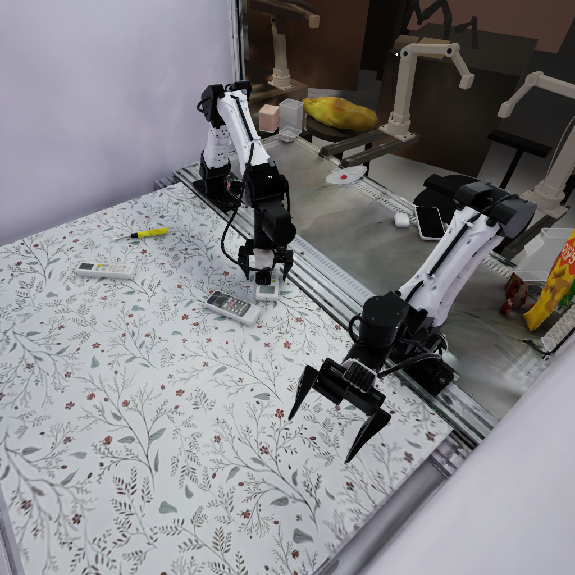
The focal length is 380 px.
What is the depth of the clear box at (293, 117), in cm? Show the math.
Actual size: about 9.4 cm
Endpoints: (279, 117), (302, 118)
Apparent size = sqrt((302 - 279)^2 + (118 - 117)^2) = 23 px
Distance = focal length * actual size / apparent size = 380 * 9.4 / 23 = 155.3 cm
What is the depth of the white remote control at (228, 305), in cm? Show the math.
Actual size: about 13.6 cm
Endpoints: (208, 297), (258, 317)
Apparent size = sqrt((258 - 208)^2 + (317 - 297)^2) = 54 px
Distance = focal length * actual size / apparent size = 380 * 13.6 / 54 = 95.7 cm
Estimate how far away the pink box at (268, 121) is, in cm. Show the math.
Actual size: about 10.7 cm
Endpoints: (268, 131), (269, 105)
Apparent size = sqrt((269 - 268)^2 + (131 - 105)^2) = 26 px
Distance = focal length * actual size / apparent size = 380 * 10.7 / 26 = 156.4 cm
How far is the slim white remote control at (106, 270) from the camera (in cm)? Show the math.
Actual size: about 15.1 cm
Endpoints: (76, 268), (135, 272)
Apparent size = sqrt((135 - 76)^2 + (272 - 268)^2) = 59 px
Distance = focal length * actual size / apparent size = 380 * 15.1 / 59 = 97.3 cm
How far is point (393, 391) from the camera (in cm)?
78.5
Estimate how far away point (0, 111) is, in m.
0.95
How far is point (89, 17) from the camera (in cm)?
94.9
